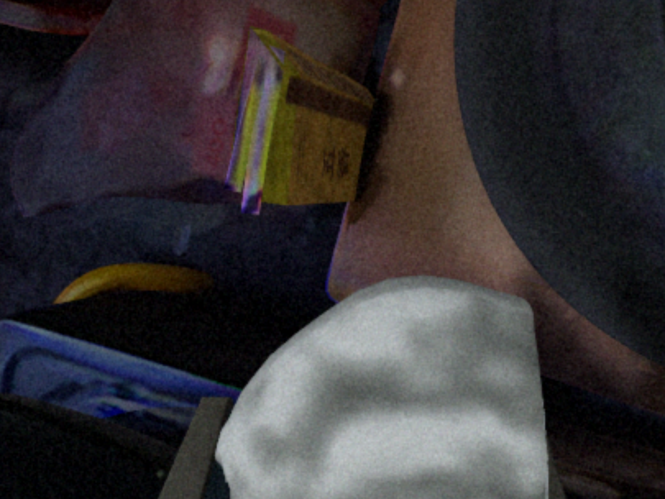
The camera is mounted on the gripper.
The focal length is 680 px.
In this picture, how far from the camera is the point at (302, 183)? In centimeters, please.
28.5 centimeters
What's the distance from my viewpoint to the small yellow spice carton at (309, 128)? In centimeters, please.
28.0 centimeters
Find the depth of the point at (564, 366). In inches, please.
12.4 inches
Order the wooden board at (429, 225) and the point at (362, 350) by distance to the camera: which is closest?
the point at (362, 350)
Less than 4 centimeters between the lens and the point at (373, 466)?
no
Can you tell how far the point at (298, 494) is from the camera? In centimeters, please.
8.0 centimeters
